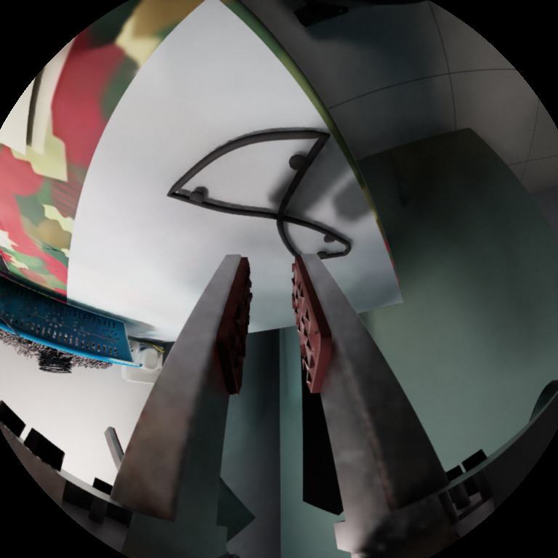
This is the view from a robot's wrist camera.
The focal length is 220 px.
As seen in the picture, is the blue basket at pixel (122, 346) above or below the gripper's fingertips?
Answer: Below.
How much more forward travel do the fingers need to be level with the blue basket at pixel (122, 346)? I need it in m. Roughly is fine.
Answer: 0.12 m.
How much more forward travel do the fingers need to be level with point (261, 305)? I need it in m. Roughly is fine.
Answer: 0.10 m.
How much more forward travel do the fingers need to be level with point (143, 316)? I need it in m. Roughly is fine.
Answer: 0.13 m.
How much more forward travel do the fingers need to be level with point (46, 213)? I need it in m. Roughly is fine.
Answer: 0.01 m.
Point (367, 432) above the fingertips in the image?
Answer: No.
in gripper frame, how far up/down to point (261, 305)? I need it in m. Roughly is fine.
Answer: Down by 0.07 m.
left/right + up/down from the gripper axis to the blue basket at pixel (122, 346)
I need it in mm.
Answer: Left by 209 mm and down by 155 mm.
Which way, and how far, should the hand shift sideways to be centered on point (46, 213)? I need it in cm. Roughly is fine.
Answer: Left by 12 cm.
